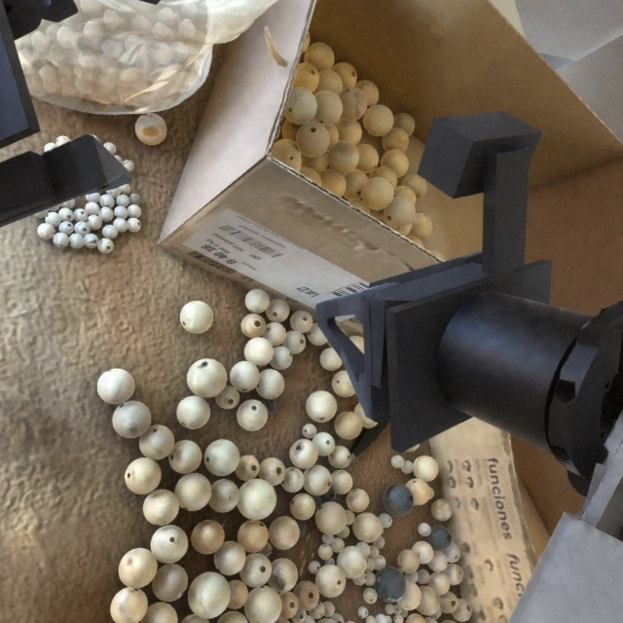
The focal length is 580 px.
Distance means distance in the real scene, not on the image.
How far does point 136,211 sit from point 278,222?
0.13m

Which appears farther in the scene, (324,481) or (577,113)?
(577,113)

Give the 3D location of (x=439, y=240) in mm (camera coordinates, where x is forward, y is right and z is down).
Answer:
(640, 142, -78)

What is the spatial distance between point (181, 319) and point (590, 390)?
31.0 cm

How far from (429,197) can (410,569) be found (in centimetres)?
38.3

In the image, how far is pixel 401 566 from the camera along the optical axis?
0.52m

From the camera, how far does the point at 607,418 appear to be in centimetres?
22.6

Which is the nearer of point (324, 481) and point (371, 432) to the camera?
point (324, 481)

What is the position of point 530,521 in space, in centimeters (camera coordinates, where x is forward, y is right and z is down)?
(62.3, 23.5, 22.6)

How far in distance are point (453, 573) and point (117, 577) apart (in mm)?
313

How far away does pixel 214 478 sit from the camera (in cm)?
44.4

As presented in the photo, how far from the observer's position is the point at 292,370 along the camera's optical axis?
1.654ft

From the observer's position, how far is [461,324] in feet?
0.80

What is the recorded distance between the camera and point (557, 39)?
149.7 centimetres

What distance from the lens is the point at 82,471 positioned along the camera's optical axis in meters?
0.39

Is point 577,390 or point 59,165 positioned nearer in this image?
point 577,390

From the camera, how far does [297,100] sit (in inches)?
19.35
